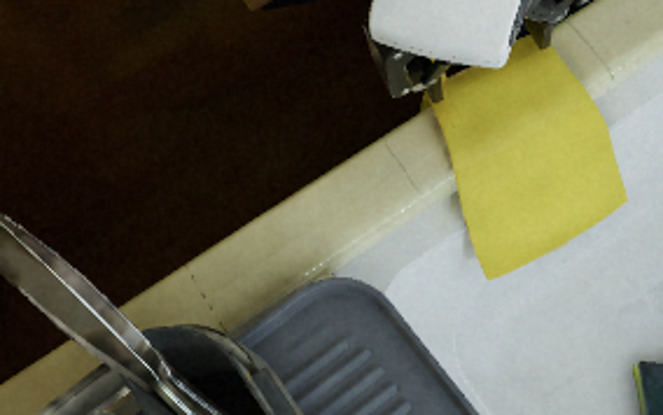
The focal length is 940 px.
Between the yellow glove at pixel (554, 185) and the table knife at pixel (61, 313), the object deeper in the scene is the yellow glove.
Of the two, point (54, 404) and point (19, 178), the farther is point (19, 178).
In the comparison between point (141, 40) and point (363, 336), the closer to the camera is point (363, 336).
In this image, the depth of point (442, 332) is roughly 72.1 cm.
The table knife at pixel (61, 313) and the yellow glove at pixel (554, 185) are 34.5 cm apart.
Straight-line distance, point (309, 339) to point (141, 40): 129.7 cm.
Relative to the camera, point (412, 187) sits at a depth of 62.1 cm.
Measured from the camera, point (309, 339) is 57.1 cm away.
